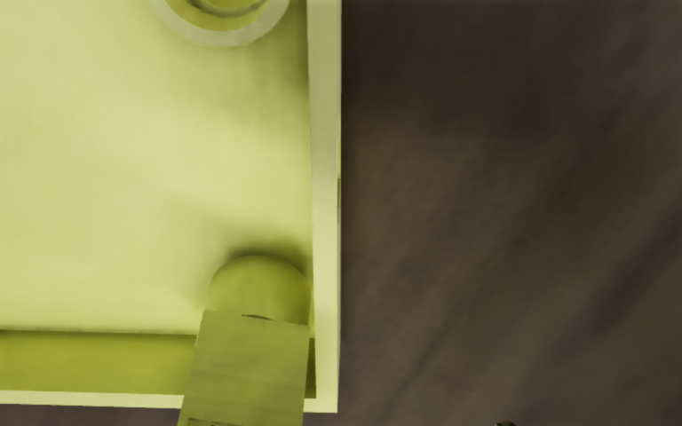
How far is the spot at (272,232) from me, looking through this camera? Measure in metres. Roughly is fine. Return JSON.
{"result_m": 0.24}
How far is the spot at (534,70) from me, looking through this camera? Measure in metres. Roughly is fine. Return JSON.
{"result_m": 0.21}
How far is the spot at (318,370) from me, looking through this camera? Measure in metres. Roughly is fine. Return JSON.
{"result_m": 0.24}
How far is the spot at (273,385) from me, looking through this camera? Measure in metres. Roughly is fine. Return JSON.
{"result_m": 0.21}
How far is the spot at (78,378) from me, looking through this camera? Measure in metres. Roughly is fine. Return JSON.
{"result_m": 0.25}
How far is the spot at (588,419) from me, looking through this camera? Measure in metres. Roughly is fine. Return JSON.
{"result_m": 0.29}
